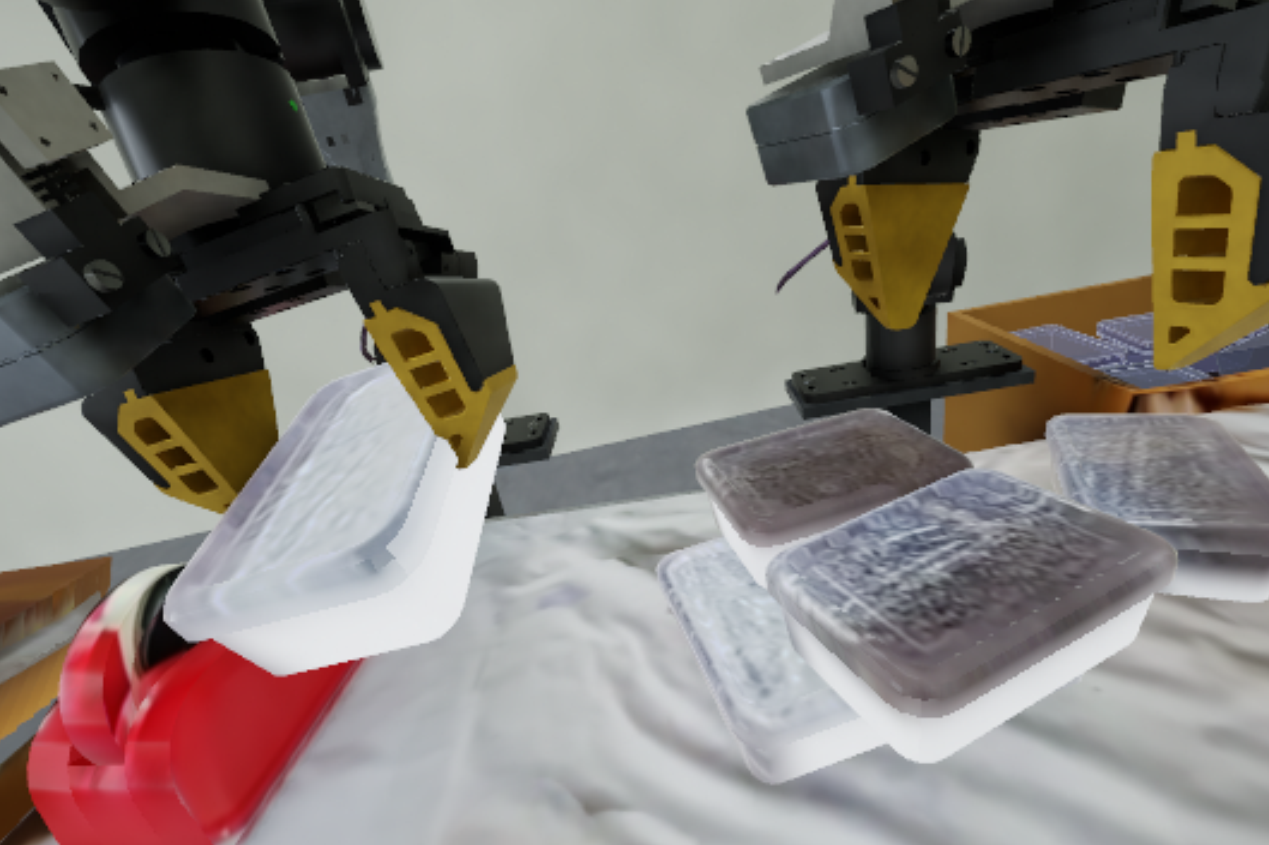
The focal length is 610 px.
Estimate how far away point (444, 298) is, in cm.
18.0
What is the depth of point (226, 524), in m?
0.206
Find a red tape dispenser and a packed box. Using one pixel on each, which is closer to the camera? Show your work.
Red tape dispenser: pixel (217, 754), depth ≈ 29.4 cm
Packed box: pixel (936, 634), depth ≈ 21.4 cm
Comparison: 21.4 < 29.4
Closer: packed box
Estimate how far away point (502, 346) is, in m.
0.221
